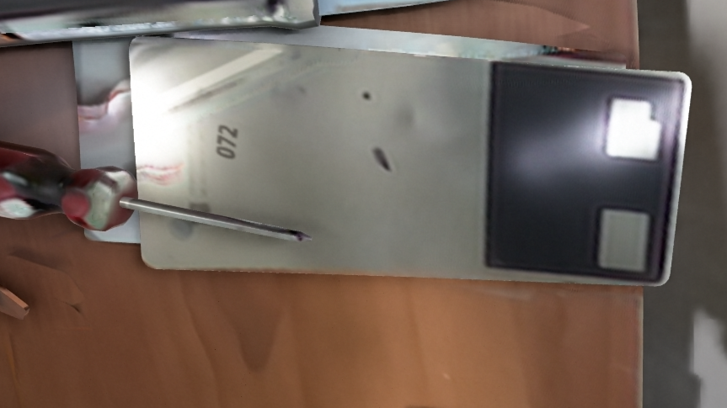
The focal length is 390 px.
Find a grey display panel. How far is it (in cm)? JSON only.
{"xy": [472, 182], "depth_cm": 11.3}
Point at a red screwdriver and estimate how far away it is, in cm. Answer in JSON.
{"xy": [90, 198], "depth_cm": 9.8}
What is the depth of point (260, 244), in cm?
11.6
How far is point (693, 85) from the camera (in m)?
0.374
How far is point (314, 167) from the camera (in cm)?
11.2
